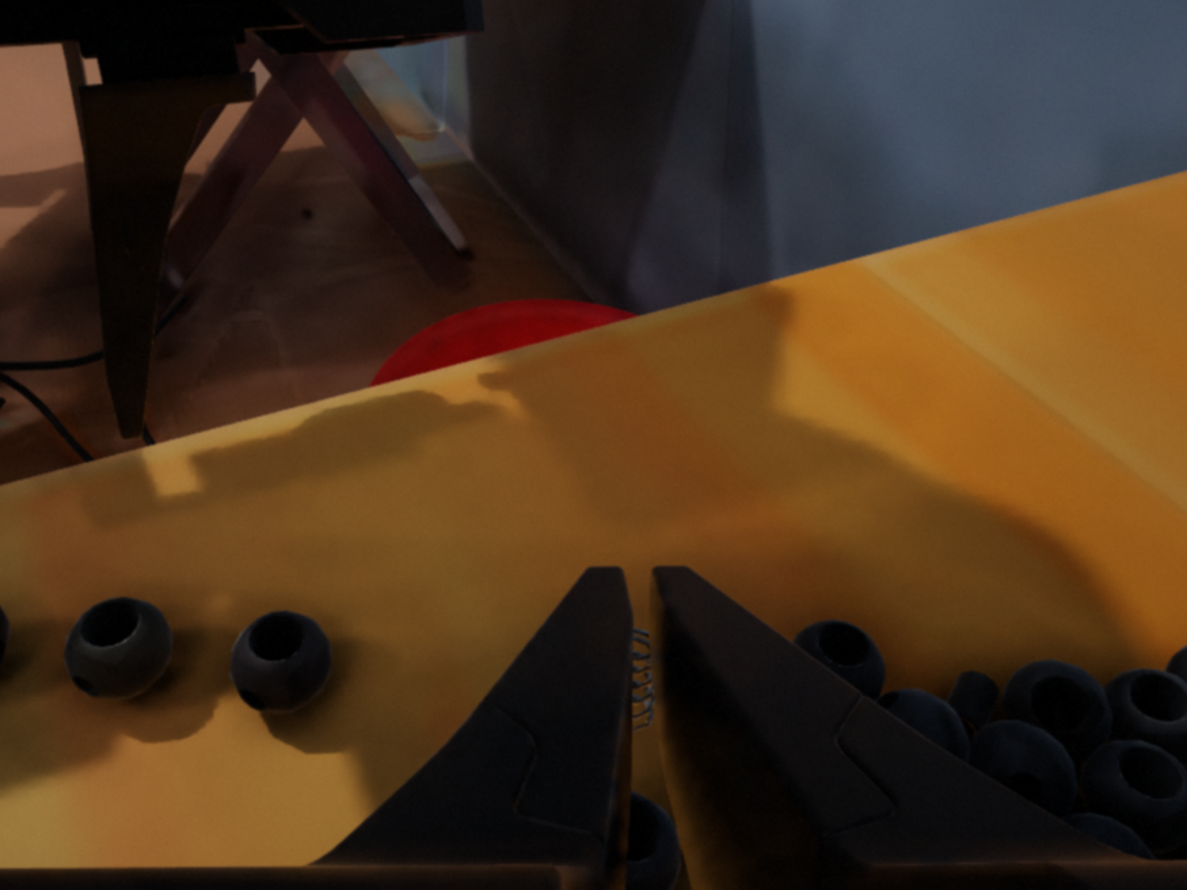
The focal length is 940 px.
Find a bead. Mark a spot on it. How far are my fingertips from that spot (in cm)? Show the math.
Where the fingertips would meet: at (632, 611), depth ≈ 10.7 cm
Bead: at (99, 657), depth ≈ 16.2 cm
Forward = object depth − fingertip depth = 16.2 − 10.7 = 5.5 cm
Right of the fingertips ≈ -8.6 cm
Down from the fingertips ≈ 2.2 cm
Straight-line distance = √(forward² + right² + down²) = √(5.5² + (-8.6)² + 2.2²) = 10.4 cm
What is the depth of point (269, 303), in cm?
108.8
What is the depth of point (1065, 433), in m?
0.25
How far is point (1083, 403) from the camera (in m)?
0.26
